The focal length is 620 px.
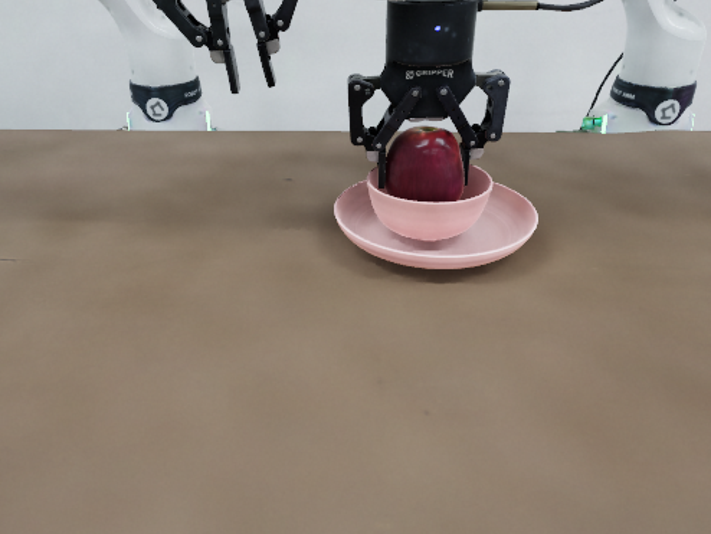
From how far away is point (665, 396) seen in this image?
0.43 m

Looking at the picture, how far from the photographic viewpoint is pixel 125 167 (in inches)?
31.44

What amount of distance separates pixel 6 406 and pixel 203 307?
0.17 metres

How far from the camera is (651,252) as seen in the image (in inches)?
23.93

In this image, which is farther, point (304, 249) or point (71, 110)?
point (71, 110)

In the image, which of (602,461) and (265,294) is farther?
(265,294)

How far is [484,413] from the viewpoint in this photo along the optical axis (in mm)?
414

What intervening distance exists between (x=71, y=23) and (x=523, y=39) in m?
1.07

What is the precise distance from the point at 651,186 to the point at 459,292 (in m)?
0.35

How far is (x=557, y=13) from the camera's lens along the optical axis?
1.42 meters

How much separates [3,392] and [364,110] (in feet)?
4.10

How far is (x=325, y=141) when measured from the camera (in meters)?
0.89

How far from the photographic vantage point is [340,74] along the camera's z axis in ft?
4.93

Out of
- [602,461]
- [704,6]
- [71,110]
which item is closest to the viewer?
[602,461]

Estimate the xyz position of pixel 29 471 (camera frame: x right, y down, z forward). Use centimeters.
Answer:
(-19.7, 12.3, 36.2)

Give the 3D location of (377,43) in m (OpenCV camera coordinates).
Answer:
(0.051, -0.524, 1.466)

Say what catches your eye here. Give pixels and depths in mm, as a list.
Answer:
- pink bowl (423, 228): 572 mm

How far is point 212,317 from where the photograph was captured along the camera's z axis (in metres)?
0.51
